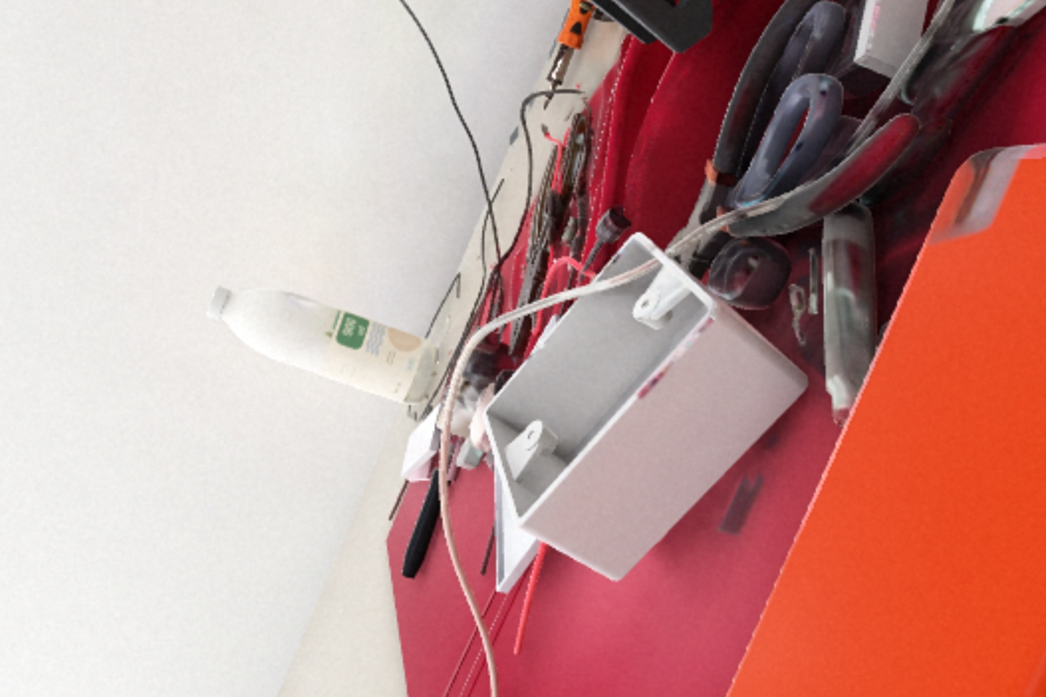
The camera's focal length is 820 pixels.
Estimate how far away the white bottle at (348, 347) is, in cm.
98.8
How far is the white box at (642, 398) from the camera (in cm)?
26.0
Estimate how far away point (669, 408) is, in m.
0.25
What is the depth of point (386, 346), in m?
1.00
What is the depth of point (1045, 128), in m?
0.21
